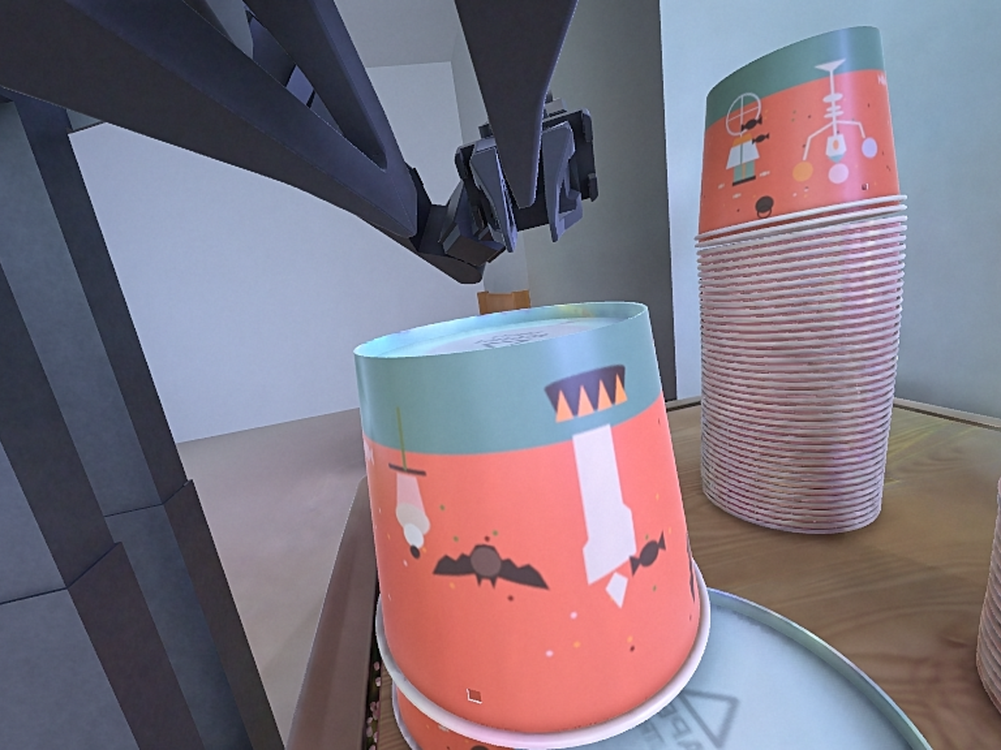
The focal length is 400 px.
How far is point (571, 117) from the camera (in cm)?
28.8
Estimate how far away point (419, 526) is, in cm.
14.3
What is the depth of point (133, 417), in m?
0.31
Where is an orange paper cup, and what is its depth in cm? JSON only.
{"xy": [493, 573], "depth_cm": 13.4}
